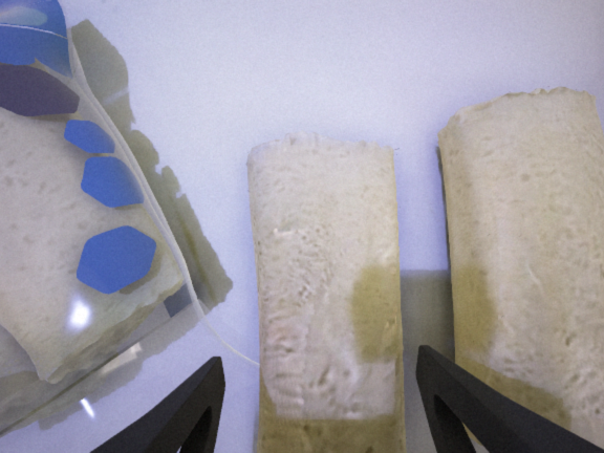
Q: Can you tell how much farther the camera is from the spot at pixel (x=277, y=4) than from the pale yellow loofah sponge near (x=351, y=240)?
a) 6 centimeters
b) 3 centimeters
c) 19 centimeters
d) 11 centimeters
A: a) 6 centimeters
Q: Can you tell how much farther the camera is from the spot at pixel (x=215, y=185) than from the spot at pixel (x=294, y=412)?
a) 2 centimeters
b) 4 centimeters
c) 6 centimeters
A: c) 6 centimeters
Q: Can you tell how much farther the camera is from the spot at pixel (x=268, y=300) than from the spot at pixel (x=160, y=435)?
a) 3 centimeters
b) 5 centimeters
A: b) 5 centimeters
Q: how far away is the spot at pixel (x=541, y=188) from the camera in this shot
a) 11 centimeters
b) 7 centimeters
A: a) 11 centimeters
